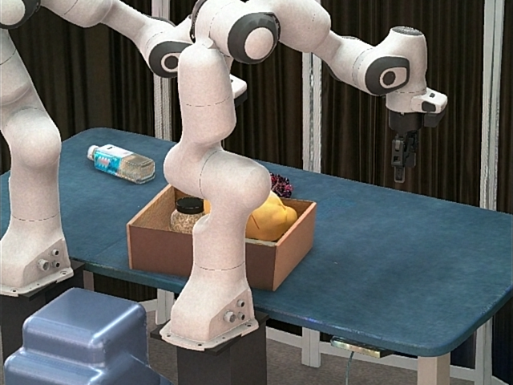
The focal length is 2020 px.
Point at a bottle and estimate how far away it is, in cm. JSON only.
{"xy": [111, 159], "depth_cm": 508.9}
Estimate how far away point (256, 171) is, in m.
4.14
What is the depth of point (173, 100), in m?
5.68
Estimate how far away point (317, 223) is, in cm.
481.3
